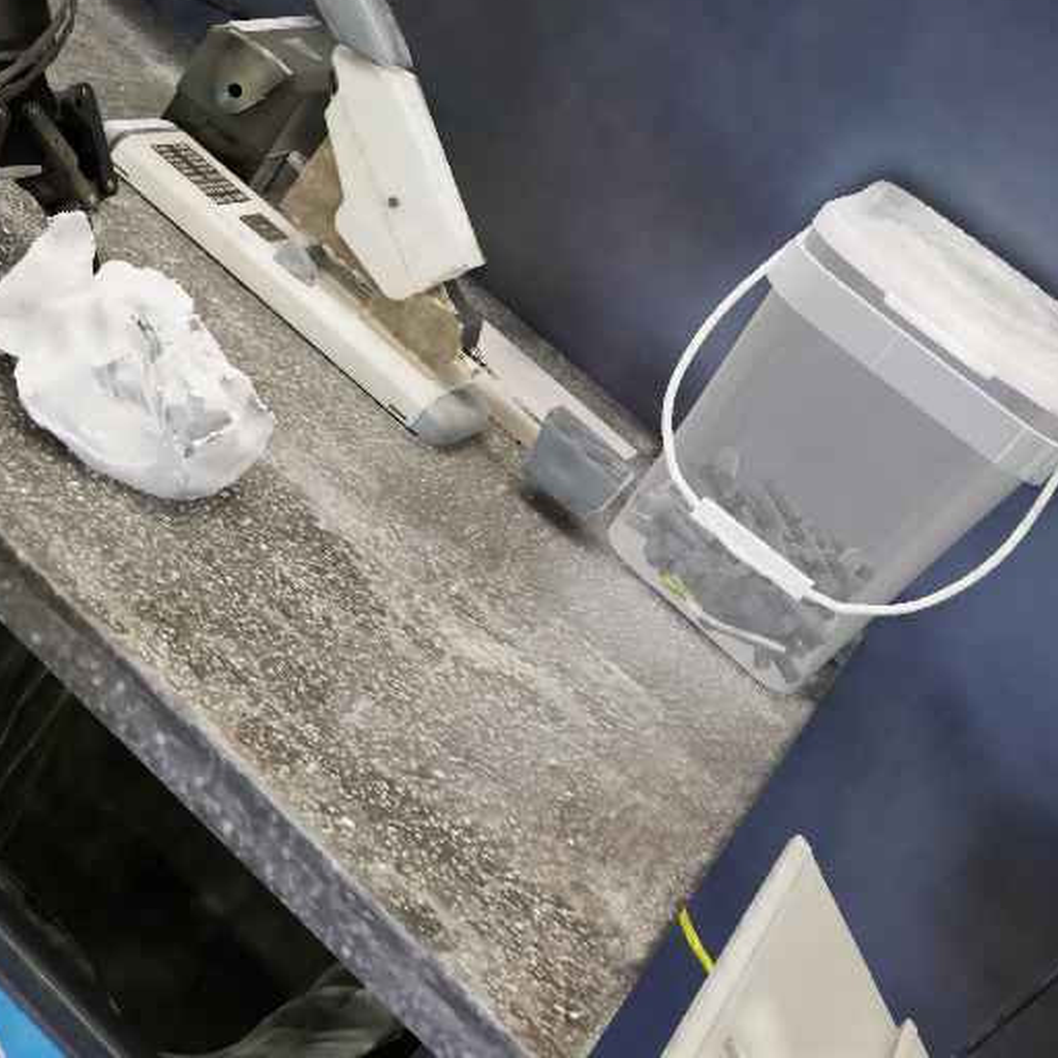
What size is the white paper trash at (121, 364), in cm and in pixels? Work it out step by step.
Real span ≈ 14.9 cm
Endpoints: (10, 272), (246, 468)
Span in the image = sqrt((246 - 10)^2 + (468 - 272)^2) = 307 px
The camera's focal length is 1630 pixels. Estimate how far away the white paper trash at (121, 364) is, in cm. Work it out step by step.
Depth = focal length * real span / span in the image = 1630 * 14.9 / 307 = 79.1 cm
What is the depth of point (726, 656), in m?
0.99
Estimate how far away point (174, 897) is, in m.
1.22
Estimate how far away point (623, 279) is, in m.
1.21
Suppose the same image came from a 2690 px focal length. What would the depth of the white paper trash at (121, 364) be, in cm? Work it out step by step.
Depth = focal length * real span / span in the image = 2690 * 14.9 / 307 = 130.6 cm
